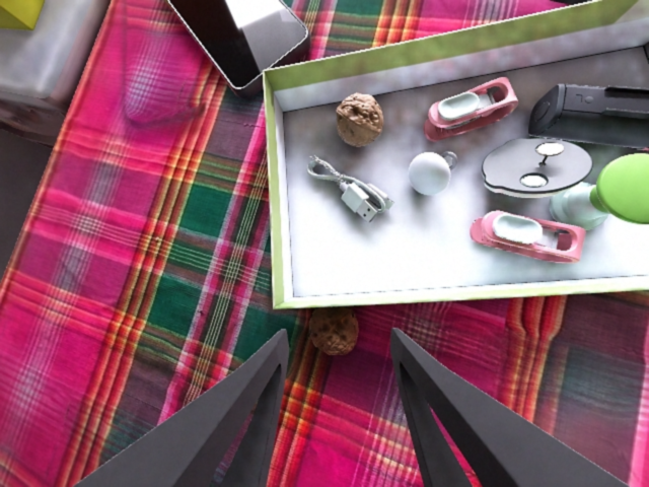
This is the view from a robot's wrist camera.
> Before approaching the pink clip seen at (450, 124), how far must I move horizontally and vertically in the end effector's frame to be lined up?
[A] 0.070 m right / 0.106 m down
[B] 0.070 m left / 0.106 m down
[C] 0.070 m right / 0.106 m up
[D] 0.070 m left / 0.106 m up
C
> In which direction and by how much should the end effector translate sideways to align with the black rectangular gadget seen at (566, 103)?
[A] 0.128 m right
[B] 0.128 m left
A
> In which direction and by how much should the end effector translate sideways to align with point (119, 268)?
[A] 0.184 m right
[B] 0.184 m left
B
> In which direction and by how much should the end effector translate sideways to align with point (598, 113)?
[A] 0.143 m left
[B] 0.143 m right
B
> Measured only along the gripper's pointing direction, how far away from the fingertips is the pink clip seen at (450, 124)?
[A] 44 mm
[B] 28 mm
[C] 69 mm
C
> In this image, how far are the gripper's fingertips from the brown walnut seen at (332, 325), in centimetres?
1.7 cm.
